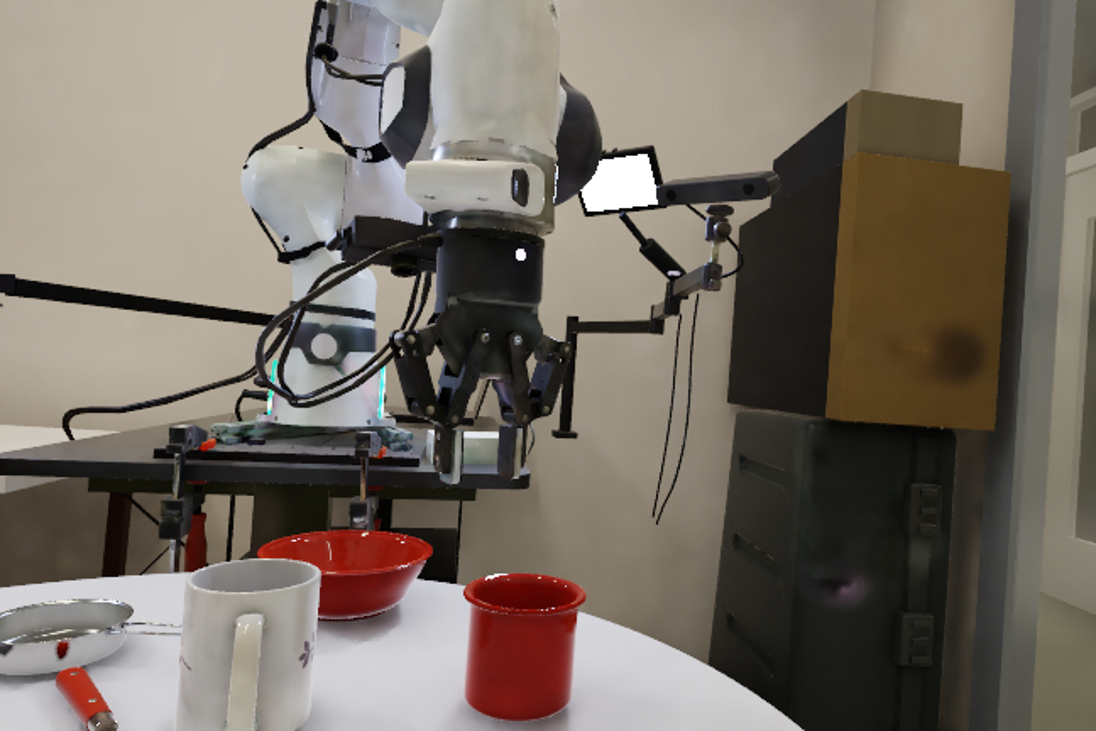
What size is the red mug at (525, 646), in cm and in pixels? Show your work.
Physical span ~ 11.2 cm
Edges: (525, 574), (525, 720)
Span in the image = 720 - 574 = 146 px
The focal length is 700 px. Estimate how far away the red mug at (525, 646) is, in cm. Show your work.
Depth = focal length * physical span / span in the image = 700 * 11.2 / 146 = 53.7 cm
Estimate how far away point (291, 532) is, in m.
0.894
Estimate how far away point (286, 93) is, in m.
1.963
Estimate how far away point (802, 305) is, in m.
1.622
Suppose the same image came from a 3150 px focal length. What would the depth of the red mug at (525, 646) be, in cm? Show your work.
Depth = focal length * physical span / span in the image = 3150 * 11.2 / 146 = 241.6 cm
